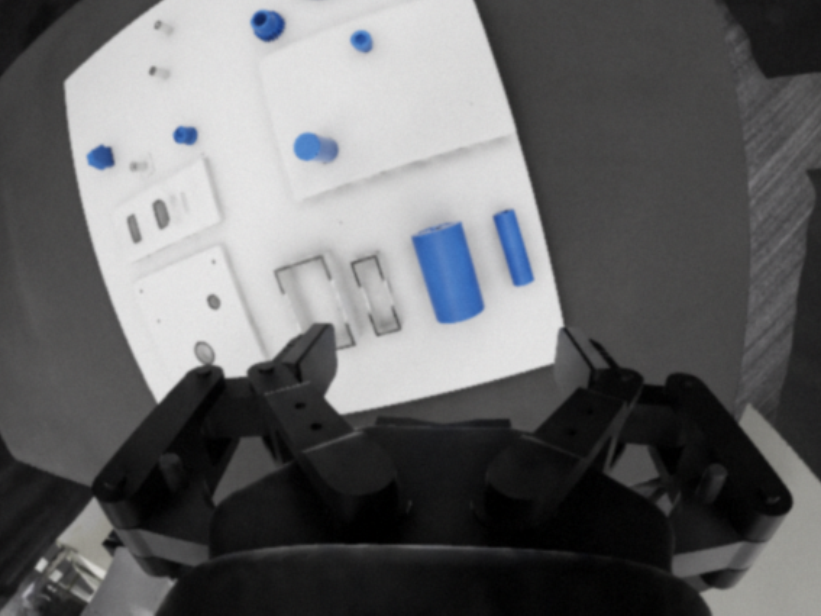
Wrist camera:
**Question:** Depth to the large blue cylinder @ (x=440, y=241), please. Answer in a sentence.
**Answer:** The camera depth at the large blue cylinder @ (x=440, y=241) is 229 millimetres.

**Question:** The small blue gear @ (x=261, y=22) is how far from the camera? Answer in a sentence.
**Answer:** Looking through the camera, the small blue gear @ (x=261, y=22) is about 218 millimetres away.

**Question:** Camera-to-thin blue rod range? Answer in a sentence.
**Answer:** The thin blue rod sits 251 millimetres from the camera.

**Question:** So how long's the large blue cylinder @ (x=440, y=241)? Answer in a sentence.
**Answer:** Along its longest axis, the large blue cylinder @ (x=440, y=241) measures 60 millimetres.

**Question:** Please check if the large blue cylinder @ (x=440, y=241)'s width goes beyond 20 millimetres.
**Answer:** yes

